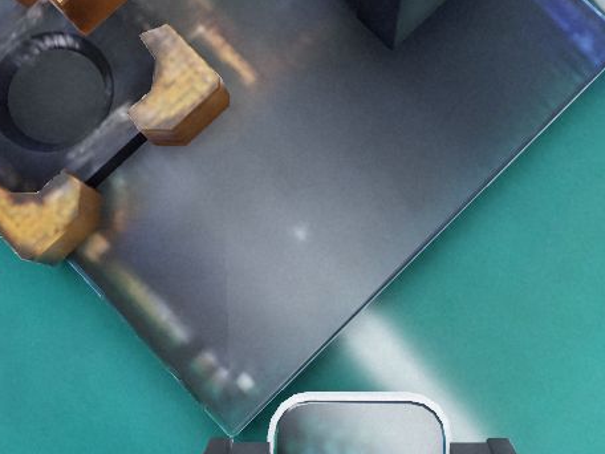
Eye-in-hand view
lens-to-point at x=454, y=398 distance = 214 millimeters
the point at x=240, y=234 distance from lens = 210 millimeters
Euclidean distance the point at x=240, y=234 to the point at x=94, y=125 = 50 millimeters
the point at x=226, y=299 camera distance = 207 millimeters
